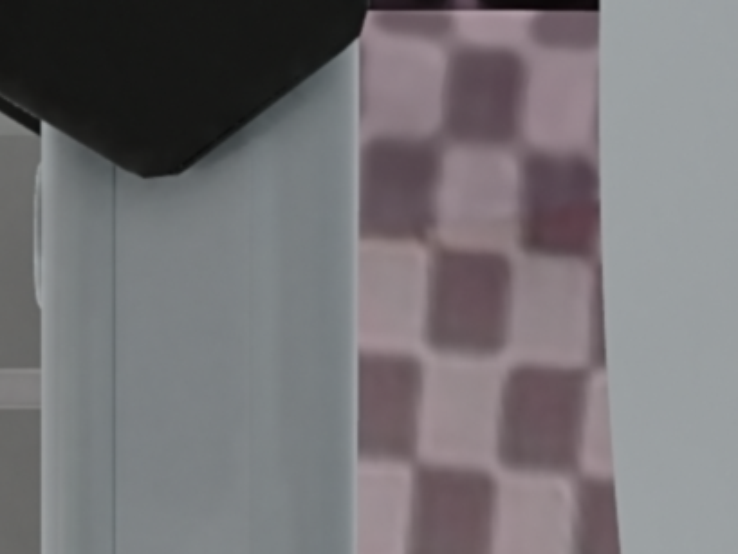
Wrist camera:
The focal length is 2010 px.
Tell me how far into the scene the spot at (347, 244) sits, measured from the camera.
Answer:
106 mm
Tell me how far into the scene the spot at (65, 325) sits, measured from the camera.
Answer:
103 mm
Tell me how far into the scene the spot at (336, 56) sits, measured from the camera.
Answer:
105 mm
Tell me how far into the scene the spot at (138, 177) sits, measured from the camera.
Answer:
103 mm
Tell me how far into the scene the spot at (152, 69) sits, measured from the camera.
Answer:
98 mm
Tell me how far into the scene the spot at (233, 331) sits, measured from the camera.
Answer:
104 mm
